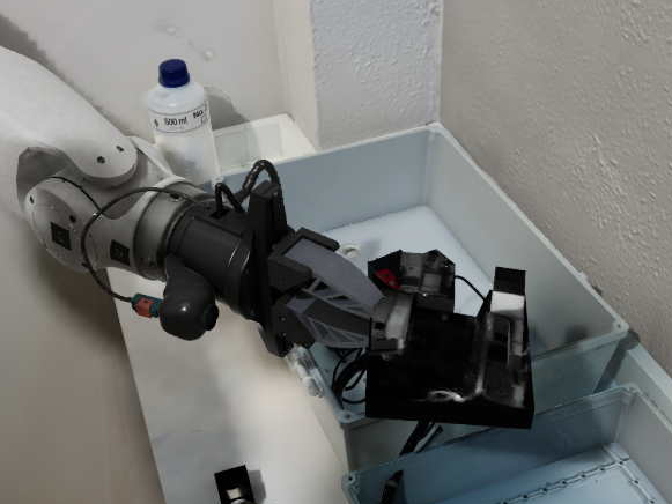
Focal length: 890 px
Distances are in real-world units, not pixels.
distance from point (622, 398) to point (643, 415) is roughly 0.022m
Point (187, 215) sits 0.634m from the camera.
The nearer to the camera, of point (643, 415) and point (441, 351), is point (441, 351).
From the viewpoint of this photo, point (575, 465) is 0.771m away.
Relative to point (622, 398), point (257, 183) is further back by 0.216m.
